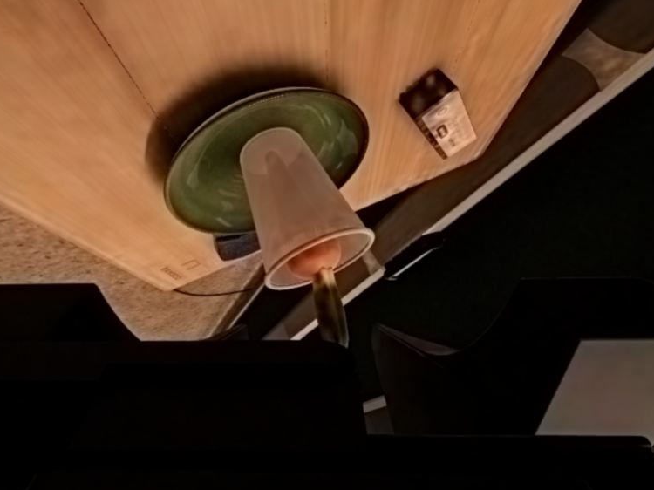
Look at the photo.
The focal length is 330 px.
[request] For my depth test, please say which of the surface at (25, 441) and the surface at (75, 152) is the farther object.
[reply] surface at (75, 152)
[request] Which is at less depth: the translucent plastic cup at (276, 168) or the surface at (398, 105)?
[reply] translucent plastic cup at (276, 168)
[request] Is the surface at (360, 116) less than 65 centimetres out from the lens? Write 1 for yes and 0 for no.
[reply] 1
